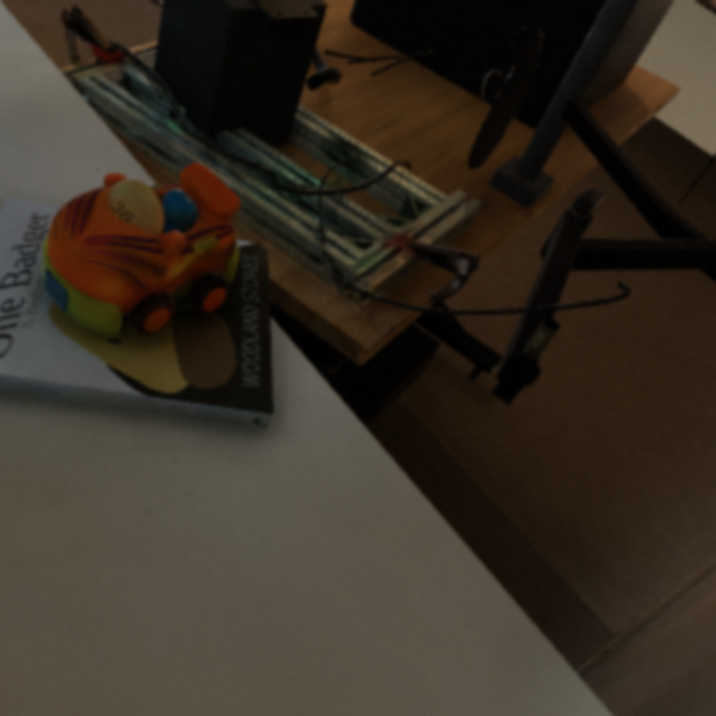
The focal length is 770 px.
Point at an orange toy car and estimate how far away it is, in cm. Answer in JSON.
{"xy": [170, 241], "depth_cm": 43.9}
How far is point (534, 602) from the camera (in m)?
1.742
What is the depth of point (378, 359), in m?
1.784
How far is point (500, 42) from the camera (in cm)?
125.9
